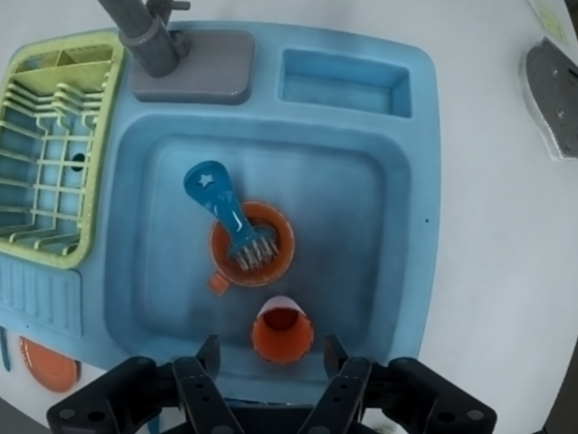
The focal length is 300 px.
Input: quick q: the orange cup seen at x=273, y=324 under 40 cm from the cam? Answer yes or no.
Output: yes
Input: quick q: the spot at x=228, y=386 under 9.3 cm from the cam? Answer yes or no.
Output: no
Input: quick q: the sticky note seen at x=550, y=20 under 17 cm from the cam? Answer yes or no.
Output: no
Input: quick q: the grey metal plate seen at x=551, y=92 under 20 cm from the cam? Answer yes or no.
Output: no
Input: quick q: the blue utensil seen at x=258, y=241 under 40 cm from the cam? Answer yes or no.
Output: yes
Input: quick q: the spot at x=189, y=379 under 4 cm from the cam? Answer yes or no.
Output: no
